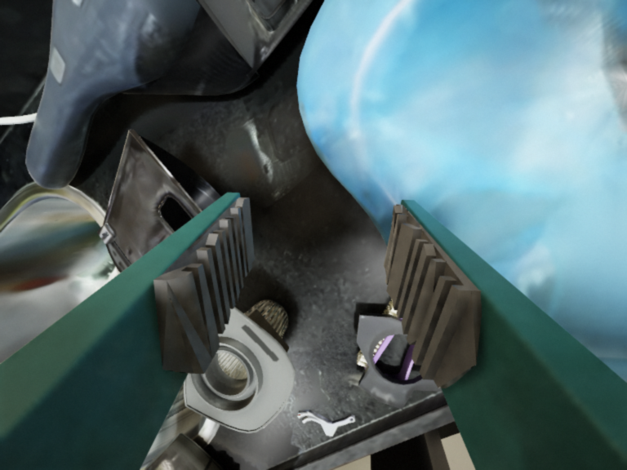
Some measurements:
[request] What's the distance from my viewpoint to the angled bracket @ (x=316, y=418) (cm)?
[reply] ~29.3 cm.
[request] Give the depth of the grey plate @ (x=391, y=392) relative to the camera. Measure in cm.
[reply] ~24.4 cm.
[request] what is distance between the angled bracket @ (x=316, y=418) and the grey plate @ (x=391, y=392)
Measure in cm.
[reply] ~10.8 cm.
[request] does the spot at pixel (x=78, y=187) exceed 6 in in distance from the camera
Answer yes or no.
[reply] Yes.
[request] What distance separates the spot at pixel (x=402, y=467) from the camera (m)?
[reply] ~0.507 m.
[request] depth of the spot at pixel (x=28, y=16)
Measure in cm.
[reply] ~24.9 cm.
